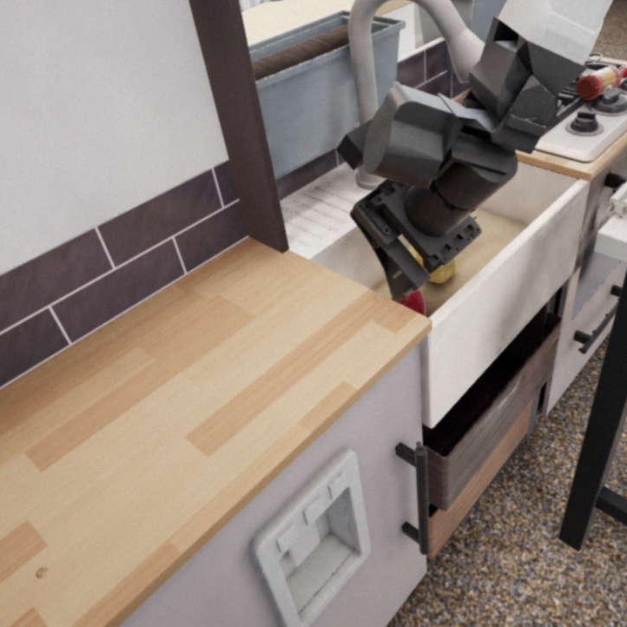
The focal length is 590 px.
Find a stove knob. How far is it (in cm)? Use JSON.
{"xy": [606, 102], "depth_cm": 80.5}
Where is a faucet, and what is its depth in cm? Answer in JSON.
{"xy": [366, 92], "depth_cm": 65.0}
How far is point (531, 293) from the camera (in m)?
0.719
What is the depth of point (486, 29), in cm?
84.8
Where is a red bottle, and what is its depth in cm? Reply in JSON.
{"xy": [595, 83], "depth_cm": 79.8}
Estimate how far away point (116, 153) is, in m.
0.503
